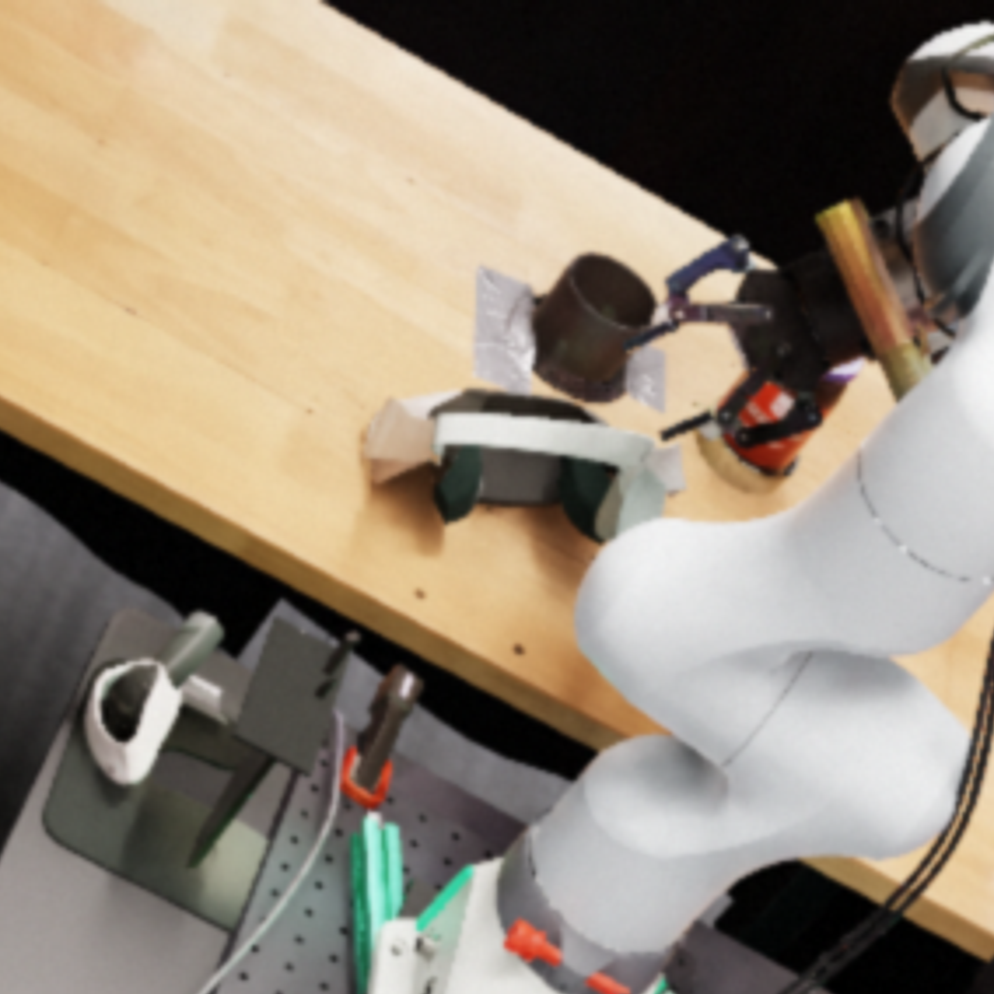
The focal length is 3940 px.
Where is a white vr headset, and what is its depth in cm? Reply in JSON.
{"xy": [505, 470], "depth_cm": 282.6}
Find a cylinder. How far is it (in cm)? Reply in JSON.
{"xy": [145, 684], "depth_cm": 252.0}
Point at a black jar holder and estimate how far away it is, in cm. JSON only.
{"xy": [561, 327], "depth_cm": 295.0}
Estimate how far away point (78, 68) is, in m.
2.900
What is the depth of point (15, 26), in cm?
289.2
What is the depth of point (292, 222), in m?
2.921
